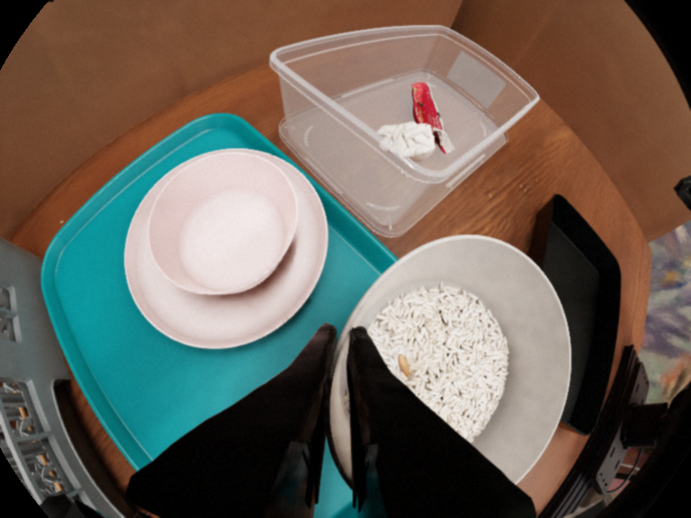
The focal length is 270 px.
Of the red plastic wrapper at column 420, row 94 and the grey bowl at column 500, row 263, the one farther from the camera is the red plastic wrapper.
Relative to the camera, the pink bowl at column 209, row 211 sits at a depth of 227 millimeters.
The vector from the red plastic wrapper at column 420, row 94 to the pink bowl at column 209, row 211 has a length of 302 millimeters.
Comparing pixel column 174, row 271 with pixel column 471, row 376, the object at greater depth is pixel column 174, row 271.
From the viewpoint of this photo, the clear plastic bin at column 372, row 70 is 284 millimeters away.
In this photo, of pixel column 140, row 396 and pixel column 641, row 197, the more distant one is pixel column 641, row 197.
